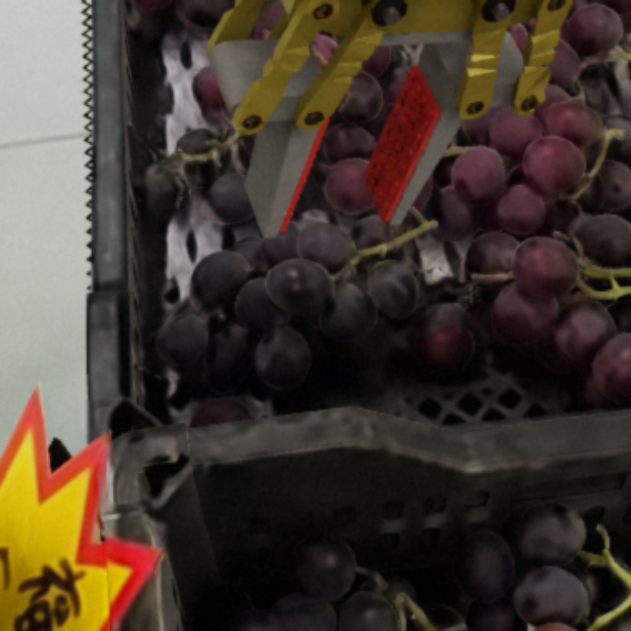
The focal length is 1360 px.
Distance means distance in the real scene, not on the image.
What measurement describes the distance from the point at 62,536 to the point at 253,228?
229mm

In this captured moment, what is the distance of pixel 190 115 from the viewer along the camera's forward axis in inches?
27.30

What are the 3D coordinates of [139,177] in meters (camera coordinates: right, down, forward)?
(-0.085, -0.066, 0.648)

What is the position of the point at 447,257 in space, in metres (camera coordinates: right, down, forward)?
(0.062, -0.028, 0.647)

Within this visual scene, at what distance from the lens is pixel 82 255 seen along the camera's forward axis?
151.8 cm

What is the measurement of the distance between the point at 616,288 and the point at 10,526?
0.863ft

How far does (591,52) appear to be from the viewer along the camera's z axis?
0.66m

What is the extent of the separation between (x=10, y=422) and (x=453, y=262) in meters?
0.87

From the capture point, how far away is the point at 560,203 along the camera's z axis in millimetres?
622

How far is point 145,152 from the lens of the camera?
0.65 meters

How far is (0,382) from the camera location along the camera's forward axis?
56.66 inches

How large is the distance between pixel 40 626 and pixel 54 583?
0.01m

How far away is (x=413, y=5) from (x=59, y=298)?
3.788ft

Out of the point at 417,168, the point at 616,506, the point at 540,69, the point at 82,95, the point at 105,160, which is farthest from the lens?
the point at 82,95

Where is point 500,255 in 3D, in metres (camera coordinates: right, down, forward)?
(0.082, -0.027, 0.607)

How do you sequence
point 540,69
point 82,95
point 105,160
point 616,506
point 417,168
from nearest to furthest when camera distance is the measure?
point 540,69 < point 417,168 < point 616,506 < point 105,160 < point 82,95

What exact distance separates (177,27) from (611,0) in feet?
0.75

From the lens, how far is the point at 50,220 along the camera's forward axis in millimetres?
1543

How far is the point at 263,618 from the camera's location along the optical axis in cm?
50.5

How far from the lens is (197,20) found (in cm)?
68.2

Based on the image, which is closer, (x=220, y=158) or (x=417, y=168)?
(x=417, y=168)

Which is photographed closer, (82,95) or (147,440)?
(147,440)

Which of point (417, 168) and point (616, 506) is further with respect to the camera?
point (616, 506)
